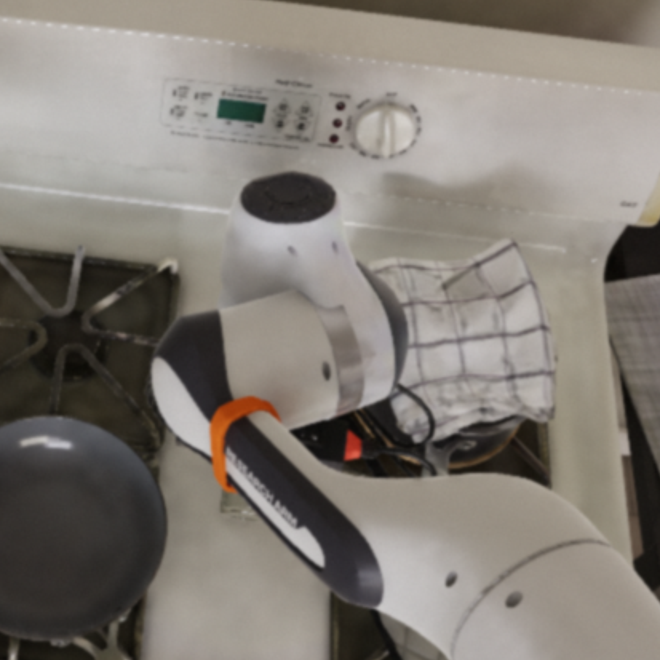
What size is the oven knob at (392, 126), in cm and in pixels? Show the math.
Real span: about 5.4 cm
Opposite edges: (359, 143), (412, 117)
Apparent span = sqrt((412 - 359)^2 + (143 - 117)^2) = 59 px
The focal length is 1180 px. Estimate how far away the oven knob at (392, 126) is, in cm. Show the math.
Depth = focal length * real span / apparent span = 1180 * 5.4 / 59 = 108.0 cm
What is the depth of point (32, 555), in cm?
105.9
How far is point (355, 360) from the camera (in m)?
0.807
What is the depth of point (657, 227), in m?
1.560
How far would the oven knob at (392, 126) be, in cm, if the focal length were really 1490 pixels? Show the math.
Depth = focal length * real span / apparent span = 1490 * 5.4 / 59 = 136.4 cm
